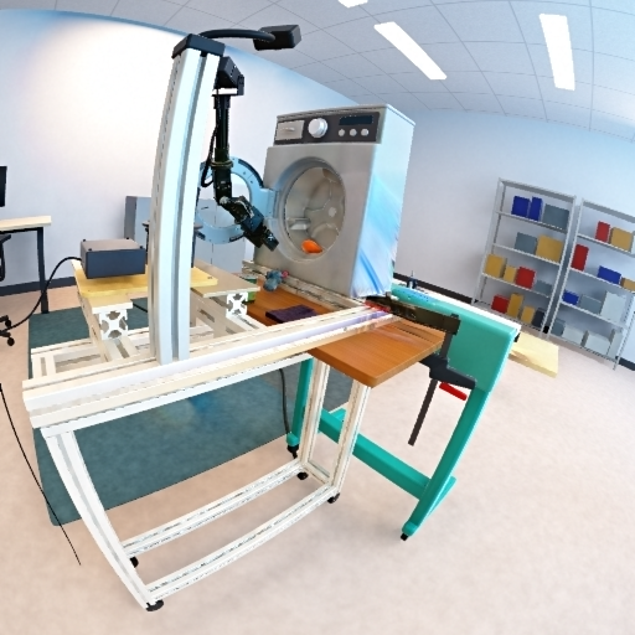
<question>between the spot at pixel (168, 449) and the spot at pixel (339, 159) which is further from camera
Return JSON.</question>
<answer>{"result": "spot at pixel (168, 449)"}</answer>
<question>Give the depth of the spot at pixel (109, 439) relative to the camera. Give it in cm. Return JSON.</question>
<answer>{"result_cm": 108.2}</answer>
<question>Find the real distance, not the image one, between the spot at pixel (182, 106) and the spot at pixel (158, 423). Give it in cm. Return JSON.</question>
<answer>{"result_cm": 133.6}</answer>
<question>The spot at pixel (109, 242) and the spot at pixel (182, 106): which one is nearer to the camera? Return JSON.</question>
<answer>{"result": "spot at pixel (182, 106)"}</answer>
<question>For this image, determine the depth of the spot at pixel (76, 422). Give it in cm. Return JSON.</question>
<answer>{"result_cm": 31.2}</answer>
